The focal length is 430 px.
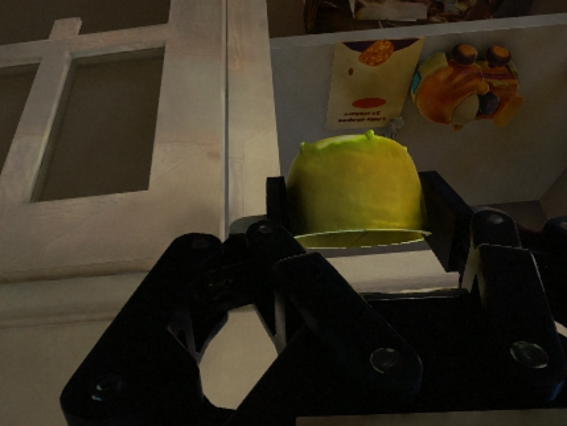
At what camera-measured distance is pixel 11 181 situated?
0.352m

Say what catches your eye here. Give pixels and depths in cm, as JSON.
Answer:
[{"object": "orange toy", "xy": [452, 91], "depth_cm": 49.2}, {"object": "booklet", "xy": [381, 72], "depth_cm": 52.7}]

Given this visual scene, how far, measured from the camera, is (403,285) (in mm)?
307

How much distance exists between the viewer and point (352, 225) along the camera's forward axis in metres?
0.138

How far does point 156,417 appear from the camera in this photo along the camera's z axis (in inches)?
2.89

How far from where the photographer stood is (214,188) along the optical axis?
0.329 meters

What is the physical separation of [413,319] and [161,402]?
0.173 feet

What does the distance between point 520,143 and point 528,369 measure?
2.292 feet

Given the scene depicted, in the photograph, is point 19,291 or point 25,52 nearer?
point 19,291

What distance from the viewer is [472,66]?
19.41 inches

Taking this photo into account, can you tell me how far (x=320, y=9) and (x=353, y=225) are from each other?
646 millimetres

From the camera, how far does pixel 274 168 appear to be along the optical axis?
1.200 ft

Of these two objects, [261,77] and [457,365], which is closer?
[457,365]

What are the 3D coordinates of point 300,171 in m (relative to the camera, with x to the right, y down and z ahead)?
(0.006, -0.015, 0.155)

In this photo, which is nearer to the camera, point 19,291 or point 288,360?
point 288,360

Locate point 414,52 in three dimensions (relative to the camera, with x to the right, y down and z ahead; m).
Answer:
(0.155, -0.190, 0.505)

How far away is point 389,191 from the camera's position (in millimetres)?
143

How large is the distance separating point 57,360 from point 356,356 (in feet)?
0.823
